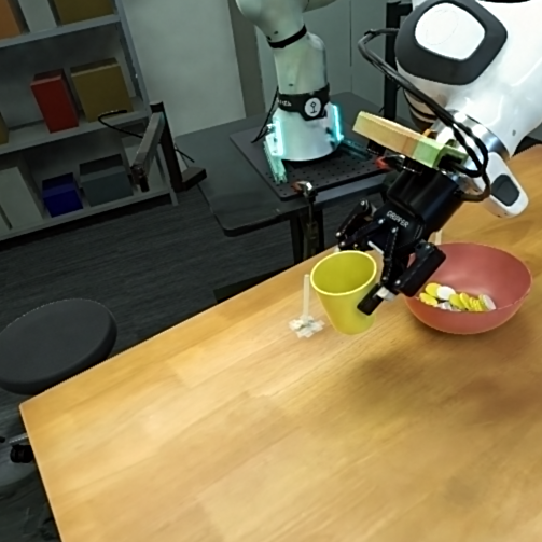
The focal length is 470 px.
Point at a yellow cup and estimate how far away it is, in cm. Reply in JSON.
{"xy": [329, 279], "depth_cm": 59.1}
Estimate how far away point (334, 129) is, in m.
1.109
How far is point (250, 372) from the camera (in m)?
0.665
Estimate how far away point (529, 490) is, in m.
0.477
